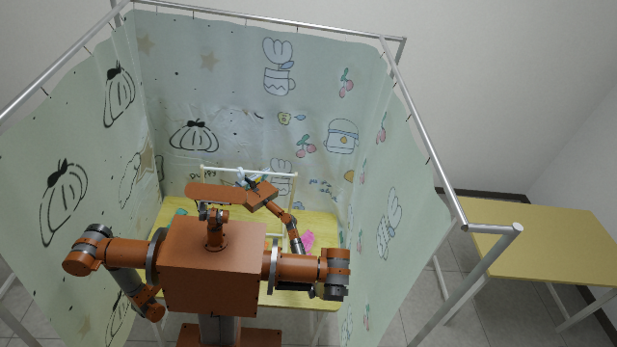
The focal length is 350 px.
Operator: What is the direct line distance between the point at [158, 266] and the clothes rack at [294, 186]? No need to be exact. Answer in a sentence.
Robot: In the real scene, the point at [158, 266] and the clothes rack at [294, 186] are separated by 0.8 m, point to point.
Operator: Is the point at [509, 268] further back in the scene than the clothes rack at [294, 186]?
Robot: Yes
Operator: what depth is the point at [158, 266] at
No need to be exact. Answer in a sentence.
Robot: The point at [158, 266] lies at roughly 0.9 m from the camera.
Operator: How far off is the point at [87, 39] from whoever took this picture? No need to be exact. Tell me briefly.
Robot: The point at [87, 39] is at a depth of 1.1 m.
